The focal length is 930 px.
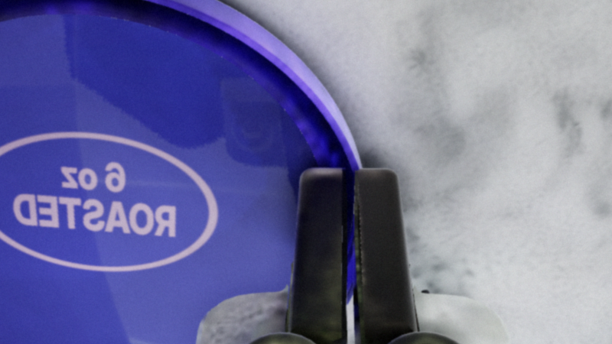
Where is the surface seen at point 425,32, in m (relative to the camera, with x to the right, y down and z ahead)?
(0.018, -0.021, 0.138)

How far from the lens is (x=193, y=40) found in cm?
13.4

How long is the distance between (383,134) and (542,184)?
0.093 feet

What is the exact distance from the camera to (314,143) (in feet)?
0.473

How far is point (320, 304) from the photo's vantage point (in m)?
0.119

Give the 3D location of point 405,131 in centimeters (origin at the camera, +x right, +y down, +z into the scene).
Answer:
(1.6, -0.7, 14.8)

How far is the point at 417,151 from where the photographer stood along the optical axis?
15.1 centimetres

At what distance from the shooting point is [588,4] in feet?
0.442

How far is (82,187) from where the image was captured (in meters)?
0.149

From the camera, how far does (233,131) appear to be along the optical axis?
14.3 centimetres

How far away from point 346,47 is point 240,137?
0.021m

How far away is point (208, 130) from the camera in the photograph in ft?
0.468

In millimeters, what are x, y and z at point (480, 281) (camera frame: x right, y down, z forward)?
(31, 20, 166)

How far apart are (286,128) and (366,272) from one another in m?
0.030

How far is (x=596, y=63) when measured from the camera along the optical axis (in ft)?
0.460

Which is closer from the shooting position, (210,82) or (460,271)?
(210,82)

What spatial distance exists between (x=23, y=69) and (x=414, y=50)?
57mm

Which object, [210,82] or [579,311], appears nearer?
[210,82]

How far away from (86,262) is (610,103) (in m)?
0.090

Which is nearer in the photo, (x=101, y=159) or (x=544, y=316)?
(x=101, y=159)
